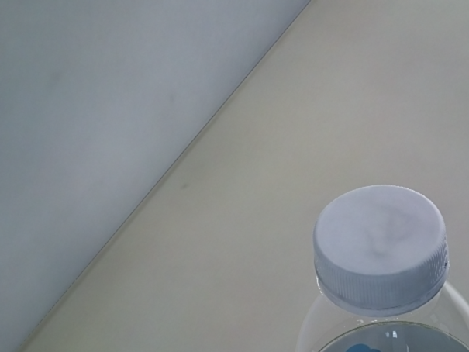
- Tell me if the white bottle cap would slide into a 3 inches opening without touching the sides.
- yes
